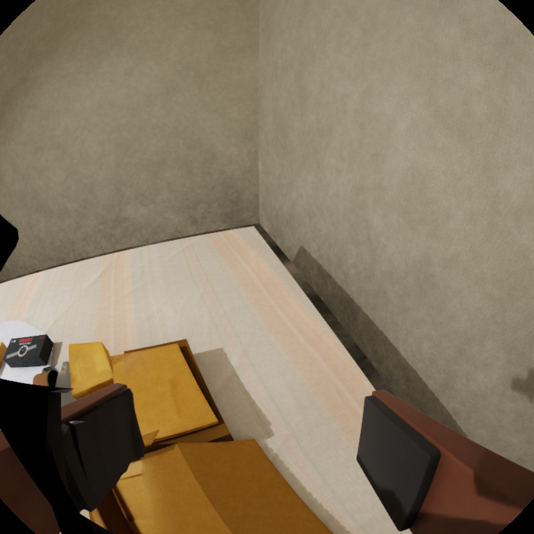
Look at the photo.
Straight-line distance, gripper fingertips to the spot at (179, 448)?

Around 13.8 inches.

To point the jaws dead-on at the spot at (203, 517), how much should they move horizontally and vertically in the gripper frame?

3.2 inches to the left and 10.8 inches down.

Is the spot at (165, 454) leftward or rightward of the gripper?

Left.

Work out how far the spot at (165, 454) is from the camera's viewpoint.

Around 10.9 inches.

How much up-down offset separates the spot at (165, 454) from the TCP's approach line in the tool frame?

8.3 inches down.

What is the projected distance from the fingertips to the spot at (203, 517) along the approach direction?

Around 6.9 inches.

